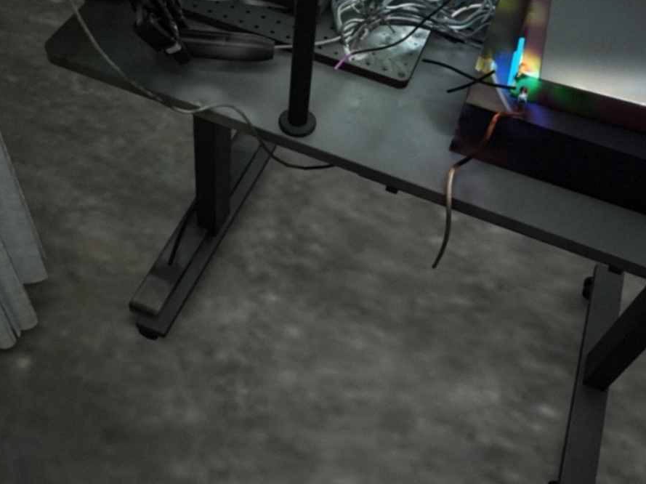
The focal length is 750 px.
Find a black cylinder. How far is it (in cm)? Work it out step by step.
Position in the image: (198, 47)
Edges: (218, 60), (223, 32)
Span in the image = sqrt((223 - 218)^2 + (60 - 32)^2) = 28 px
True span ≈ 3.8 cm
Distance = focal length * true span / span in the image = 750 * 3.8 / 28 = 101.8 cm
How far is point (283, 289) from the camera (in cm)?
178.9
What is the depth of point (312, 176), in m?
2.022
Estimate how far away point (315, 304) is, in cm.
177.5
